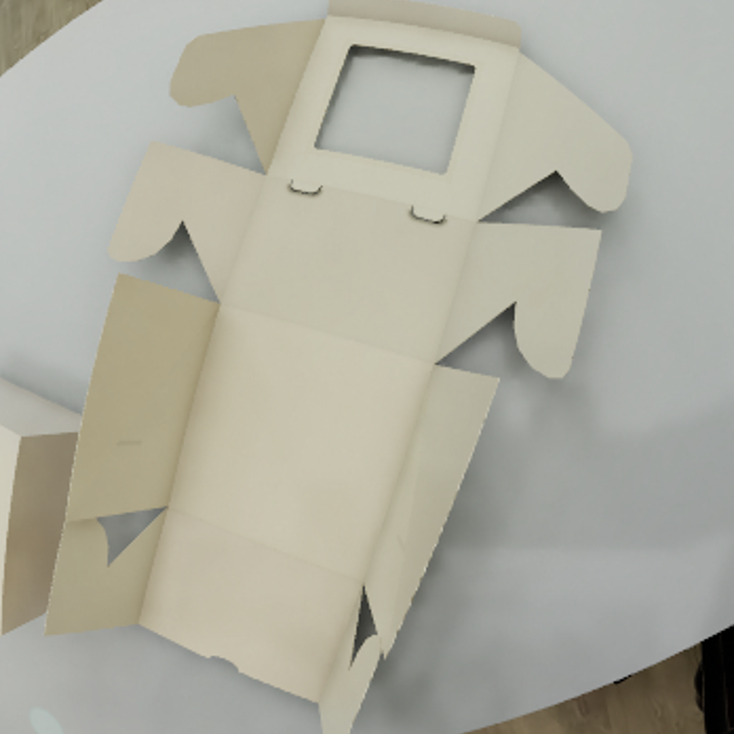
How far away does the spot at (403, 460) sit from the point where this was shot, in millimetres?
about 252 mm
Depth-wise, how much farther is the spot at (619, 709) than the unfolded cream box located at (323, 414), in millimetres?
about 685 mm
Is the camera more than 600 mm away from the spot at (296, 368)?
no
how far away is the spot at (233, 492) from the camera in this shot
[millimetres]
about 265 mm
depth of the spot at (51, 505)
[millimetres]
about 236 mm
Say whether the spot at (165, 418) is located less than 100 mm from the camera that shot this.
no
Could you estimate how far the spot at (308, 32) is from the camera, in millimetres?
about 267 mm
